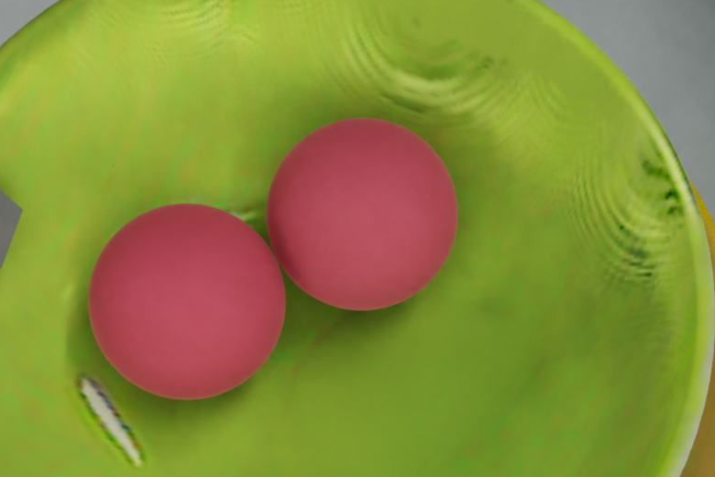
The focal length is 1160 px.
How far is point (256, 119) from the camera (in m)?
0.259
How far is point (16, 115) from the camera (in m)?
0.233
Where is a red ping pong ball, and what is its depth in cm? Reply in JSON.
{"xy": [369, 217], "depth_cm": 22.0}
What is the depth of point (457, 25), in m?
0.239
